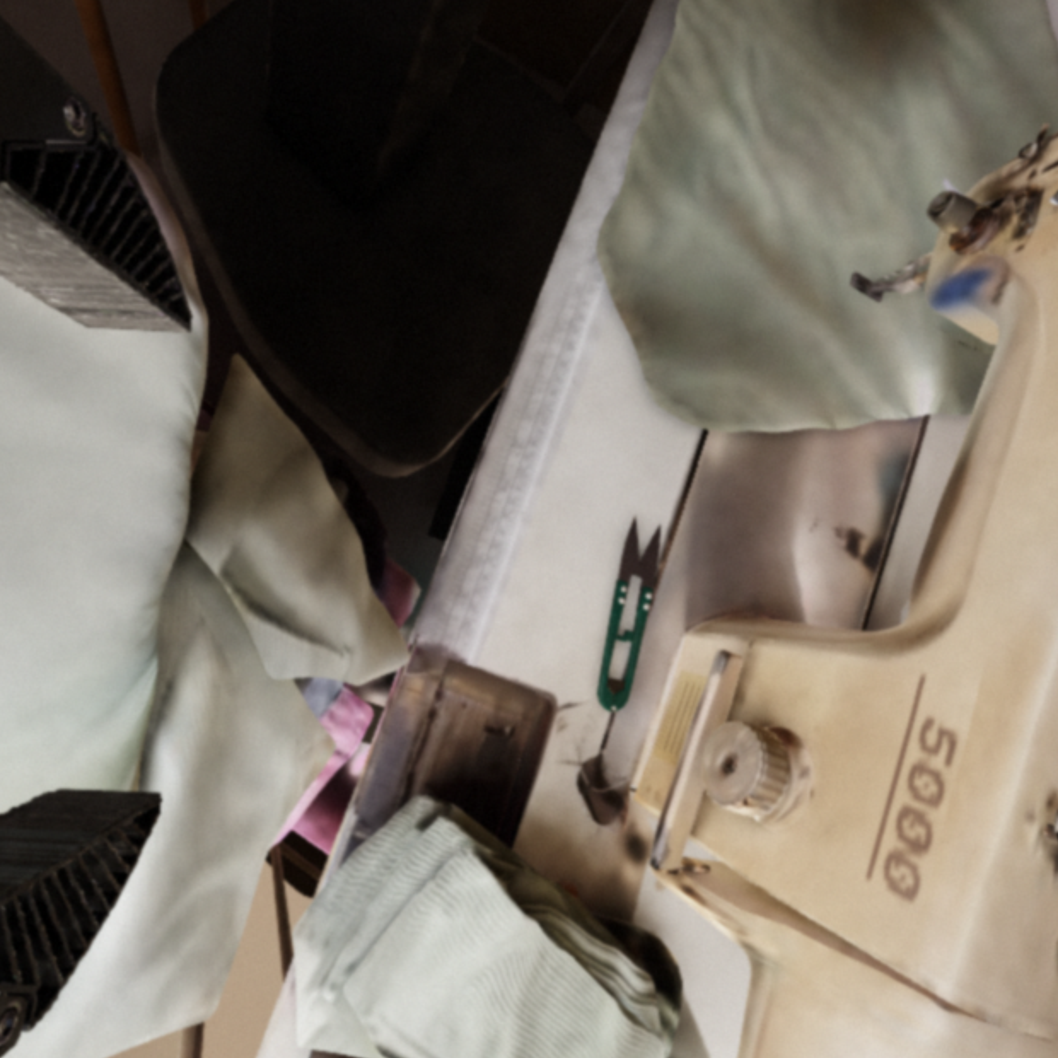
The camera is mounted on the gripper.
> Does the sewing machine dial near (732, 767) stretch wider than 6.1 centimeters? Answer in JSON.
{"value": false}
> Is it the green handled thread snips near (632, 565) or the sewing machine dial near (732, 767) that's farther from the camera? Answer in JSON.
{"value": "green handled thread snips"}
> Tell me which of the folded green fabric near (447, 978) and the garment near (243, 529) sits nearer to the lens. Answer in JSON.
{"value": "garment"}
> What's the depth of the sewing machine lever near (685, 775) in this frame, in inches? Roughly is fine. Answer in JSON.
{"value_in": 16}
